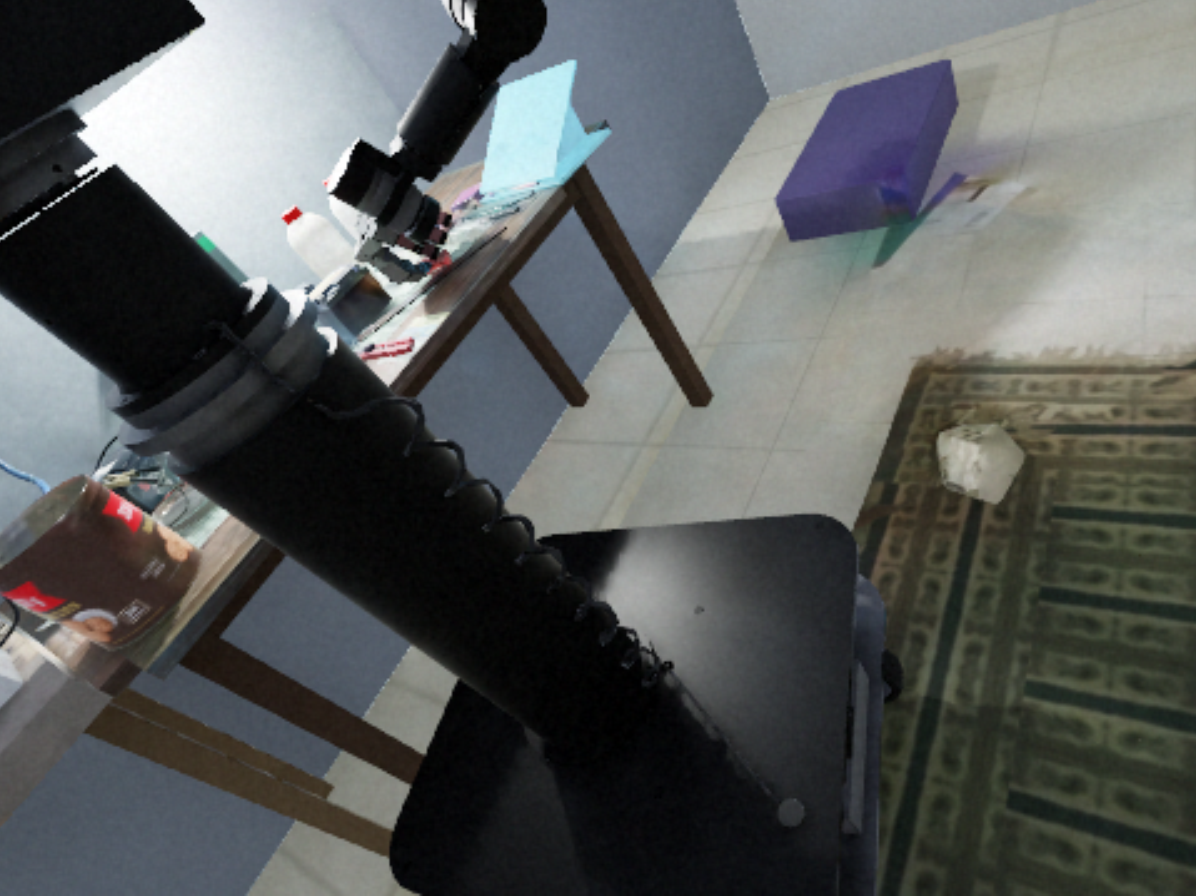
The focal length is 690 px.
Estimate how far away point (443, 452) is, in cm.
65.5
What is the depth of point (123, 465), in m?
1.061
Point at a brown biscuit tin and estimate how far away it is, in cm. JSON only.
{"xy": [121, 577], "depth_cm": 81.9}
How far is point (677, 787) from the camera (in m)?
0.781
